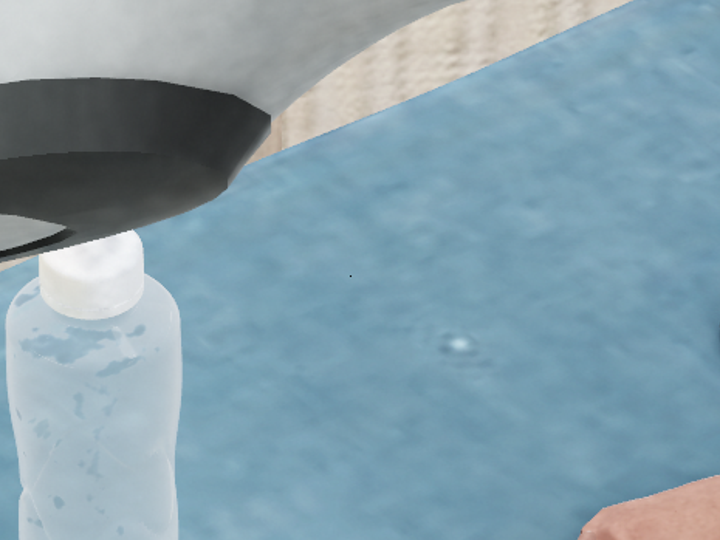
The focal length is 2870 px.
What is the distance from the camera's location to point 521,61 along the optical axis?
1.291 meters

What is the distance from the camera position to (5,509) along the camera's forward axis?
1.052 m

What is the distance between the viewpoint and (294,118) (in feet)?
6.174

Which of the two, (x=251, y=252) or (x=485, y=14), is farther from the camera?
(x=485, y=14)

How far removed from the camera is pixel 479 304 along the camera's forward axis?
3.790ft

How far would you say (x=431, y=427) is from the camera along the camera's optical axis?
109.6cm

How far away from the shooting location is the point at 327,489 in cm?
106.7

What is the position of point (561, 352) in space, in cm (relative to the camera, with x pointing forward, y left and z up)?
(113.4, -8.0, -3.2)

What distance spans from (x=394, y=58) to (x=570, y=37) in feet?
1.850

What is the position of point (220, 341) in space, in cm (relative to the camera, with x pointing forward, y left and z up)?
(113.2, 5.5, -2.8)

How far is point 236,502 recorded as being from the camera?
3.477 feet

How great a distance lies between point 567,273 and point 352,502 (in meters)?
0.165

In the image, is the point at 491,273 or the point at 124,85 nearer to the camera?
the point at 124,85

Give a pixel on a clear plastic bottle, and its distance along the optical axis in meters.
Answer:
(89, 491), 0.911 meters

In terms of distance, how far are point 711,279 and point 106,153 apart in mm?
770

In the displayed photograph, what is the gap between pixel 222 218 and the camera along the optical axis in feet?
3.915

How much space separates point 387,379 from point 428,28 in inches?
30.14

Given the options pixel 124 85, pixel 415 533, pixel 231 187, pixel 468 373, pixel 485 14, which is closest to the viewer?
pixel 124 85
